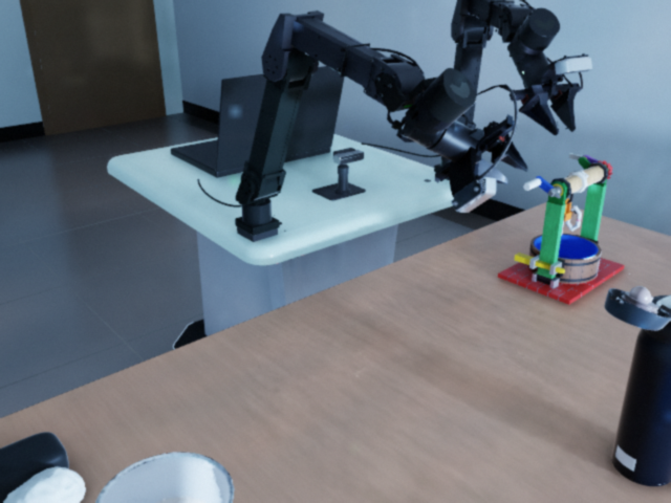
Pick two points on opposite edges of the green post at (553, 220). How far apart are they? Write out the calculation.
Physical size: about 14.3 cm
Endpoints: (547, 262), (559, 181)
Size in pixels = sqrt((559 - 547)^2 + (262 - 181)^2) = 82 px
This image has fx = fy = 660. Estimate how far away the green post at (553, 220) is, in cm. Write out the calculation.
Depth = focal length * physical size / size in pixels = 660 * 14.3 / 82 = 115.1 cm
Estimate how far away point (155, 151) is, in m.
1.912
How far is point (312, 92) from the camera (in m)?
1.748
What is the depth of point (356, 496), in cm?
71.8
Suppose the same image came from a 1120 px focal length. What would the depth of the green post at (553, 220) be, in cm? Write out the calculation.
Depth = focal length * physical size / size in pixels = 1120 * 14.3 / 82 = 195.3 cm
